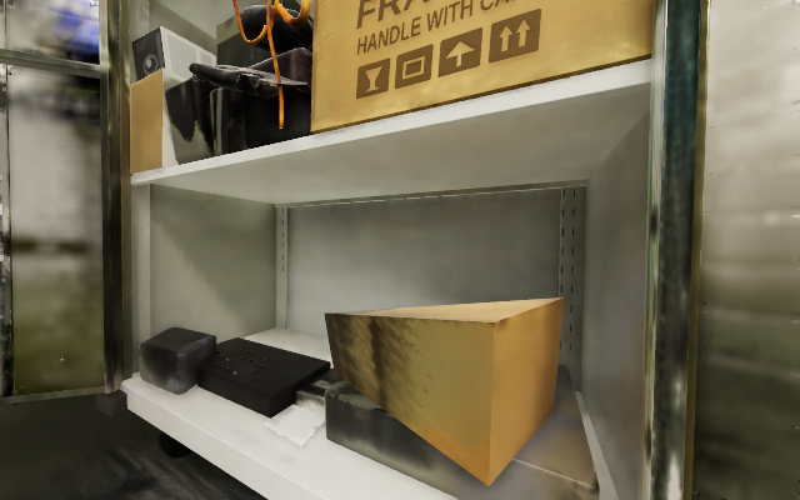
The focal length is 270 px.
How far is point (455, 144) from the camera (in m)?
0.353
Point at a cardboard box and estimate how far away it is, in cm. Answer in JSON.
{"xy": [148, 119], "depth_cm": 52.3}
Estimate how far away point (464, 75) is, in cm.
25.3
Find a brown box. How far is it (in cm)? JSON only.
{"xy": [421, 378], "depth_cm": 28.3}
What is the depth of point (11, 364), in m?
0.504
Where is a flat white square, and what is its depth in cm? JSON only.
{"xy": [299, 430], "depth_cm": 41.1}
